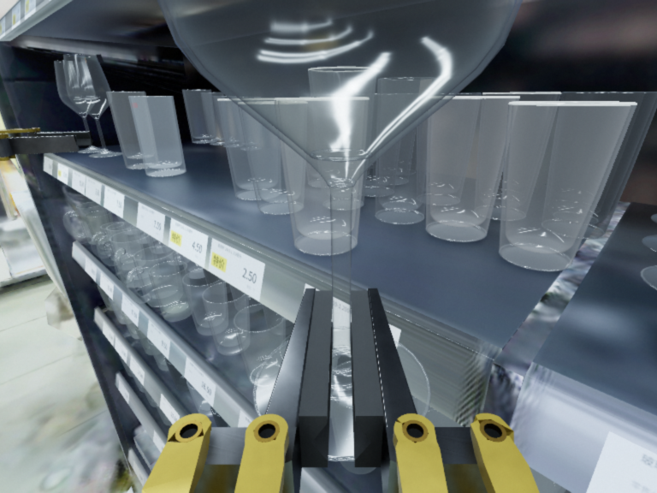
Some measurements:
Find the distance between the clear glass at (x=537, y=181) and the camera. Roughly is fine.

26 cm

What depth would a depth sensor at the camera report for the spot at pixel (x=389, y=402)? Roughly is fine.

10 cm

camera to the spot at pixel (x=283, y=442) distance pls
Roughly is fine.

8 cm

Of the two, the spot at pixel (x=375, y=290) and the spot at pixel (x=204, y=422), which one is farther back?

The spot at pixel (x=375, y=290)

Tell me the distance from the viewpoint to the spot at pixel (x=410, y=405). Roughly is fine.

10 cm

